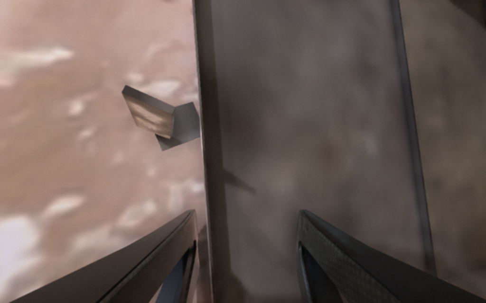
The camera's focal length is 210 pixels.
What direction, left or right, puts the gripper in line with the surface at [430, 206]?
right

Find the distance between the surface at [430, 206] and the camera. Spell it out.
one hundred nineteen millimetres

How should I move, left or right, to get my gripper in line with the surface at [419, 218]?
right

